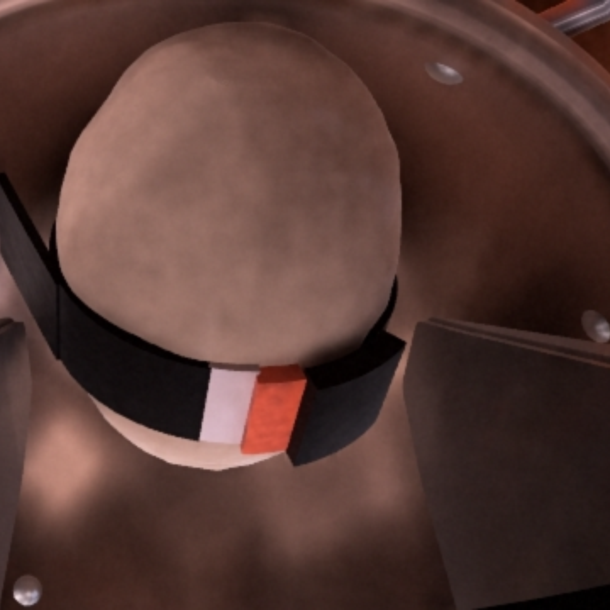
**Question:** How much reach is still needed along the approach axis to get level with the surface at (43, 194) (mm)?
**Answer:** 14 millimetres

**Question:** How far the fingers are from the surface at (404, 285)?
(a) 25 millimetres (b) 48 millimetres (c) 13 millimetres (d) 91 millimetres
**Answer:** a

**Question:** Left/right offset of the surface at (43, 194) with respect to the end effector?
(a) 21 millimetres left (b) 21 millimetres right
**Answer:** a

